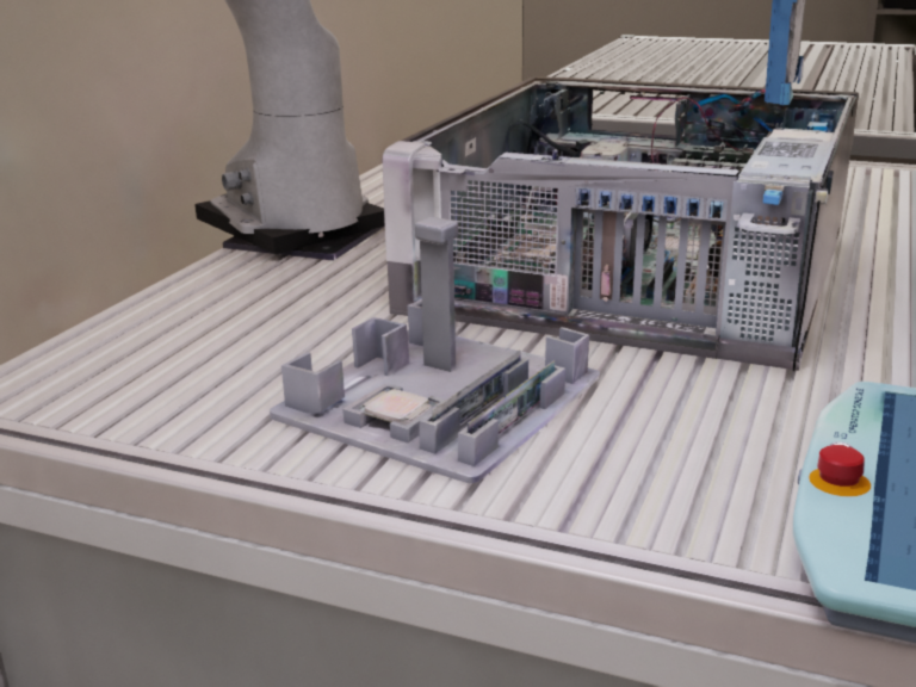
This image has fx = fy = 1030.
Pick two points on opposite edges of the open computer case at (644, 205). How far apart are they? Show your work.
Actual size ~ 45.5 cm
Endpoints: (382, 169), (839, 233)
Apparent size = sqrt((839 - 382)**2 + (233 - 169)**2) = 461 px
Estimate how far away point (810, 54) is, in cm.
267.9
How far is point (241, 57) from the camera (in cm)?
236.8
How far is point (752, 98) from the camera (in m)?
1.252
